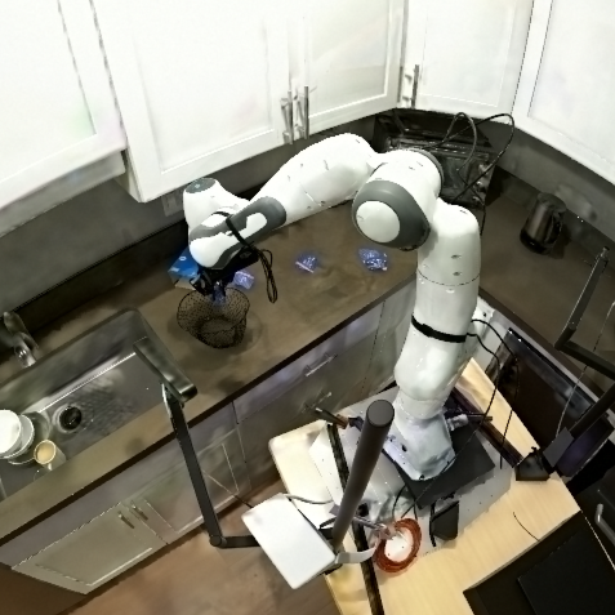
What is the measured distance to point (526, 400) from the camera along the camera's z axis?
60.34 inches

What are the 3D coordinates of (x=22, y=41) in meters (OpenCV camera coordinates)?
(-0.488, -0.502, 0.585)

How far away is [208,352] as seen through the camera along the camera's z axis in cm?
123.4

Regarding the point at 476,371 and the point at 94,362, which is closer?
the point at 476,371

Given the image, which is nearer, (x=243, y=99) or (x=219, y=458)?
(x=243, y=99)

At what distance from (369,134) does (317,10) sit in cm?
95.9

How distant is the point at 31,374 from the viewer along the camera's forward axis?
1.210 meters

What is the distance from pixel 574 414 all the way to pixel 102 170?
1624 mm

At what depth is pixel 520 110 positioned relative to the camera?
1.310 m

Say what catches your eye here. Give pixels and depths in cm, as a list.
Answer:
- cabinet door [88,567]: 124.8 cm
- drawer [288,375]: 132.3 cm

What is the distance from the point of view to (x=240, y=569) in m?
1.600

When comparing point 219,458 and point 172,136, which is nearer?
point 172,136

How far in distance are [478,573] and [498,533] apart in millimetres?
117

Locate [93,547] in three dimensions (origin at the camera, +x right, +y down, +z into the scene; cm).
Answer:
(-69.0, 78.8, 118.3)

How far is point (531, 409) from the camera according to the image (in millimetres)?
1526

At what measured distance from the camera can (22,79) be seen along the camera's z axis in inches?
24.73

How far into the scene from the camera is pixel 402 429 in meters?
0.996

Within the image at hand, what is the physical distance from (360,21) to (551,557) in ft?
4.721
